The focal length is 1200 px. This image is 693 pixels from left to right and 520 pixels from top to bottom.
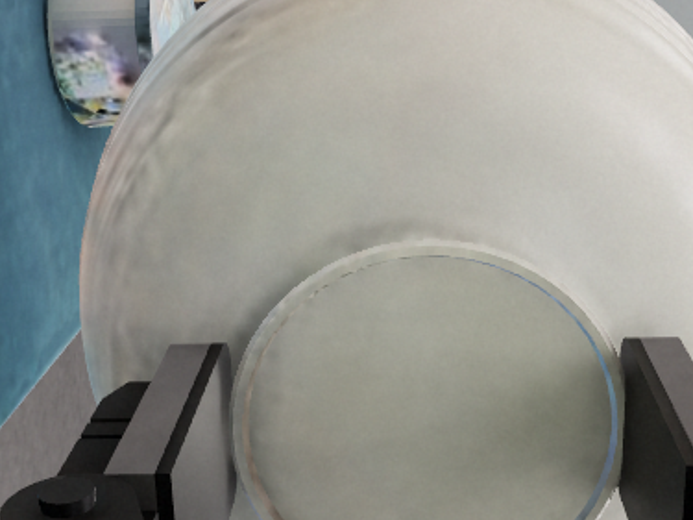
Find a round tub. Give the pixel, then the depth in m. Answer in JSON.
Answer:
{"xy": [104, 24], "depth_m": 0.665}

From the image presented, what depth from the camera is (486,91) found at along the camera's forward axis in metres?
0.151

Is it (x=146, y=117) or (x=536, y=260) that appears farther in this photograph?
(x=146, y=117)

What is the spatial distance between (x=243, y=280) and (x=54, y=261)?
1.777 ft

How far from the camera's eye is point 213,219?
0.510ft

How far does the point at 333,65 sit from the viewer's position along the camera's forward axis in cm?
15.5

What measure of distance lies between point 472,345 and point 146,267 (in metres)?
0.045

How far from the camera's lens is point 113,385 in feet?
0.559

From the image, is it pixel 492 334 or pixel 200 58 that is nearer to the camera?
pixel 492 334

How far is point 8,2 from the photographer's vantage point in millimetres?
625

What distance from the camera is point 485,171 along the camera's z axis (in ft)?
0.488

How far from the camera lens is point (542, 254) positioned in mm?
149

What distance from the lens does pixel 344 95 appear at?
15.3cm

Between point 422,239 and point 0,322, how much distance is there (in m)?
0.490

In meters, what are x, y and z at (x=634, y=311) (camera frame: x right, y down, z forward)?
(0.037, 0.007, 0.152)

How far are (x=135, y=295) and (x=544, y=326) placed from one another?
2.17 inches

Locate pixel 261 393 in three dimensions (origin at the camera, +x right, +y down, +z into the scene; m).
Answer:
(-0.011, 0.017, 0.152)
